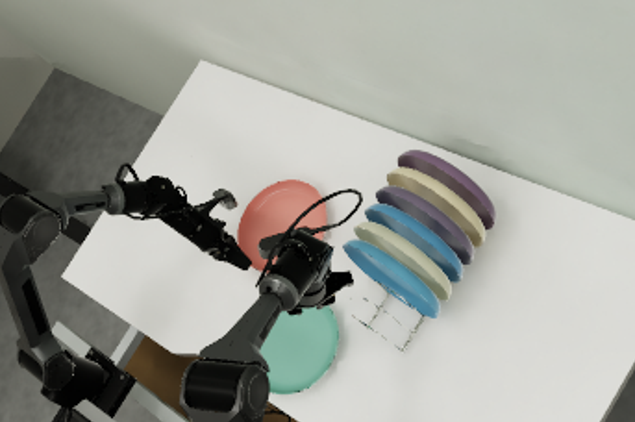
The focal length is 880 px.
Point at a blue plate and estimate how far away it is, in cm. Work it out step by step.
Position in the image: (376, 263)
Edge pixels: (348, 240), (438, 312)
Size in the image = sqrt((438 - 348)^2 + (312 - 240)^2) = 115 px
Real size: about 18.7 cm
Distance from the camera = focal length * real size / size in the image = 880 * 18.7 / 115 = 143.1 cm
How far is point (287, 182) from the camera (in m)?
1.747
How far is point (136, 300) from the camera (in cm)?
184.9
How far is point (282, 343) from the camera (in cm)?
163.1
